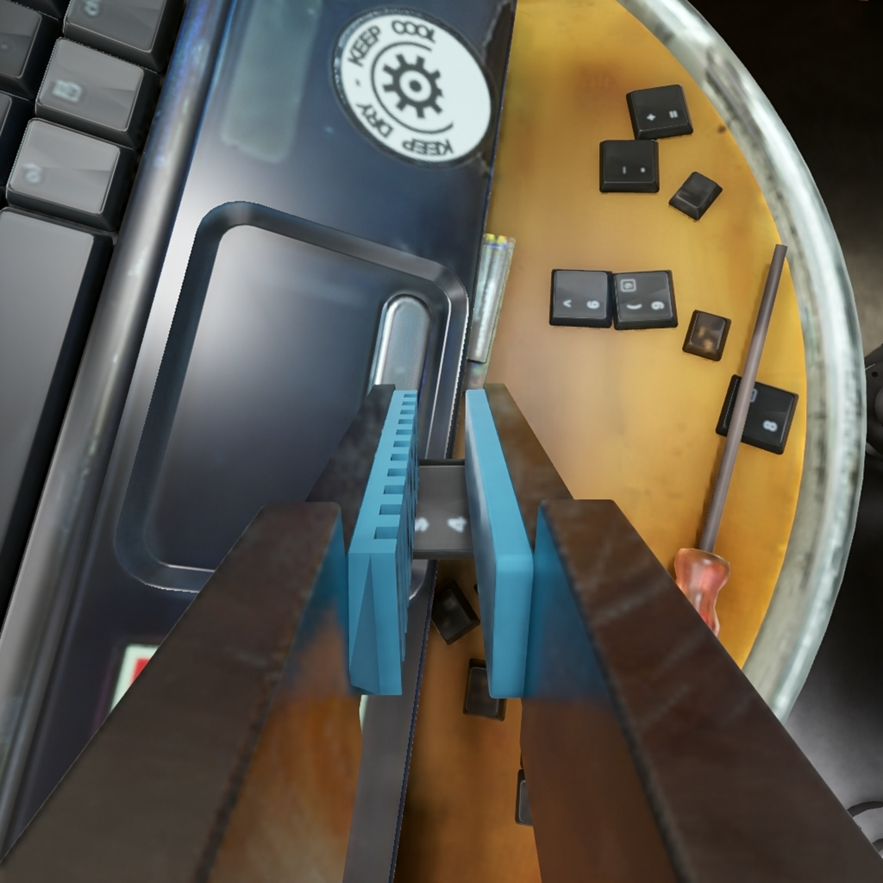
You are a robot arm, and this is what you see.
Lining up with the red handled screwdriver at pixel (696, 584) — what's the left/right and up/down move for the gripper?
Adjust 6.1 centimeters right and 4.5 centimeters down.
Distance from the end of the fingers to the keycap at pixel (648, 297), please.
9.1 centimeters in a straight line.
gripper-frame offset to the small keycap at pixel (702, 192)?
Should be 7.9 centimeters right, 4.3 centimeters up and 8.4 centimeters forward.
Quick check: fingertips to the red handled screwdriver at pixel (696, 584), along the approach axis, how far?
1.5 centimeters forward.
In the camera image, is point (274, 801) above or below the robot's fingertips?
In the camera image, point (274, 801) is below the robot's fingertips.
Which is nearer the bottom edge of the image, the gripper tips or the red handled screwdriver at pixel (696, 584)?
The red handled screwdriver at pixel (696, 584) is closer to the bottom edge than the gripper tips.
